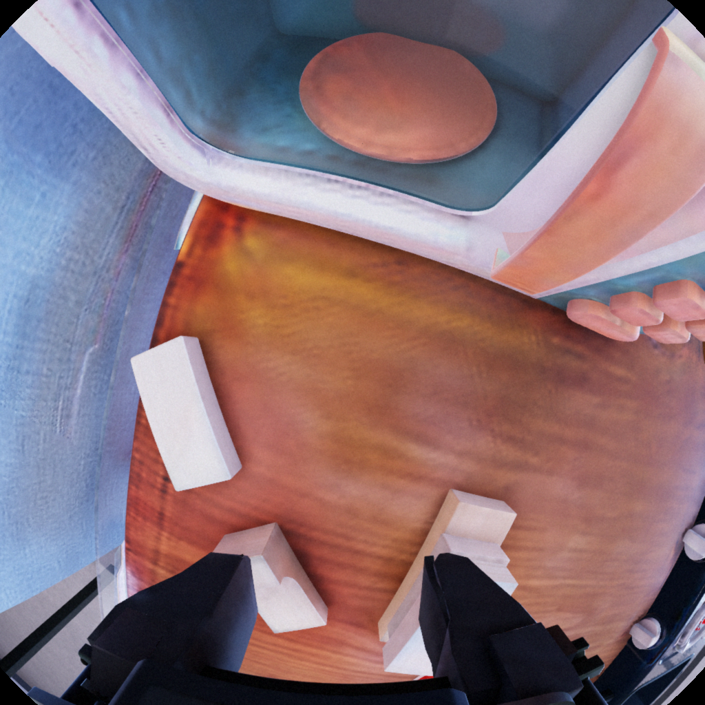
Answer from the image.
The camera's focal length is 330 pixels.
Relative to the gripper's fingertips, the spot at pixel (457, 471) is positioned 5 centimetres right, 1 centimetre up and 6 centimetres forward.
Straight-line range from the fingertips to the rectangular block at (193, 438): 8 centimetres.
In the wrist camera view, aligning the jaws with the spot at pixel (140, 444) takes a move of 10 centimetres left and 2 centimetres up.
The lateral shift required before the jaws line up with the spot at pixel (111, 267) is 21 centimetres left.
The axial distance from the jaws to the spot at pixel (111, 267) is 16 centimetres.
